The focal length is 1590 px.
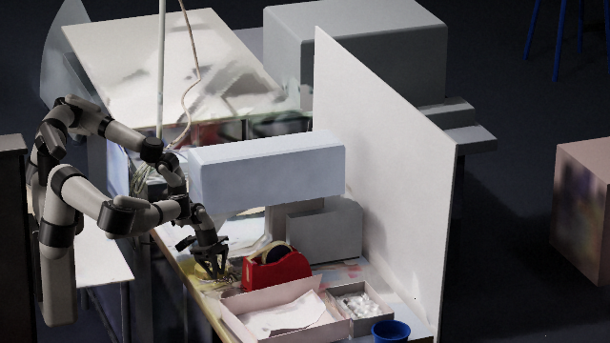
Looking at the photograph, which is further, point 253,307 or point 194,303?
point 194,303

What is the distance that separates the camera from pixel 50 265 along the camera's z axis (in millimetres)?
4344

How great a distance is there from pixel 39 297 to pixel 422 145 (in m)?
1.139

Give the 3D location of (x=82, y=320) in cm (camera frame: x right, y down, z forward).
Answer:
(-81.3, 54.5, 581.7)

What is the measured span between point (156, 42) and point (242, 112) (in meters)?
0.752

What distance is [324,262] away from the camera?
15.323ft

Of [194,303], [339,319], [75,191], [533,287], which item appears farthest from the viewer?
[533,287]

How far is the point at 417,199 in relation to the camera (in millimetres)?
4310

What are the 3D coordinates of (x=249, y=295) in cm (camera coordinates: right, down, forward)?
(-15.4, 34.4, 439.6)

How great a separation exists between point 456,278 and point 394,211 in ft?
4.799

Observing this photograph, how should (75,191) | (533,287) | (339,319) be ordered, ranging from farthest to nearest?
(533,287), (339,319), (75,191)

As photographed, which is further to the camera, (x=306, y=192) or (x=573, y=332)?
(x=573, y=332)

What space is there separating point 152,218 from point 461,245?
255.5 centimetres

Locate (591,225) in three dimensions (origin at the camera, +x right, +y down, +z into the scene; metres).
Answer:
(1.090, 0.205, 6.056)

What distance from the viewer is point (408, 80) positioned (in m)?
5.526

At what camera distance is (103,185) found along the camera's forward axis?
6.172m

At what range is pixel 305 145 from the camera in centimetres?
451.6

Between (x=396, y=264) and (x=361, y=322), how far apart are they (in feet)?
0.918

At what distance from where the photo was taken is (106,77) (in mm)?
5681

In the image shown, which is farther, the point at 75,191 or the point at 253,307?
the point at 253,307

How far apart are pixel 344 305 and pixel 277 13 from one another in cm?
150.3

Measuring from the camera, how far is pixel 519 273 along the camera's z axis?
242.85 inches

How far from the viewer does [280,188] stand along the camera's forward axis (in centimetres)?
450.9
